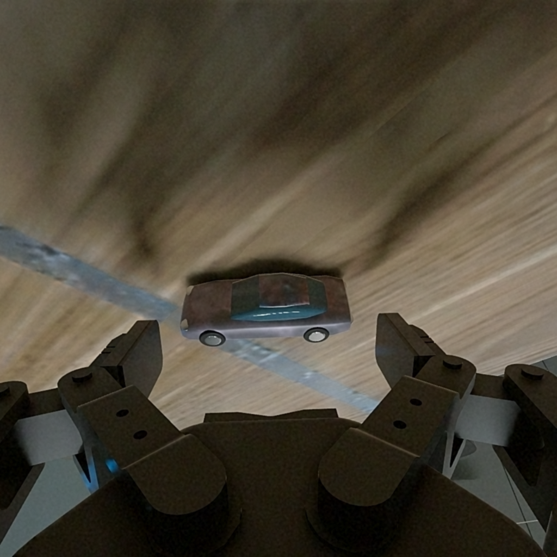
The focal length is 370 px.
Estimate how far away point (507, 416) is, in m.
0.10
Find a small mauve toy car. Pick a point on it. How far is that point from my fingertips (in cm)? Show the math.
Where the fingertips would meet: pixel (269, 332), depth ≈ 15.4 cm
Small mauve toy car: pixel (229, 301), depth ≈ 15.7 cm
Forward = object depth - fingertip depth = 15.7 - 15.4 = 0.3 cm
Right of the fingertips ≈ -1.7 cm
Down from the fingertips ≈ -1.2 cm
Straight-line distance = sqrt(forward^2 + right^2 + down^2) = sqrt(0.3^2 + (-1.7)^2 + (-1.2)^2) = 2.1 cm
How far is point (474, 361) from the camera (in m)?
0.24
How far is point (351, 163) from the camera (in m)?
0.13
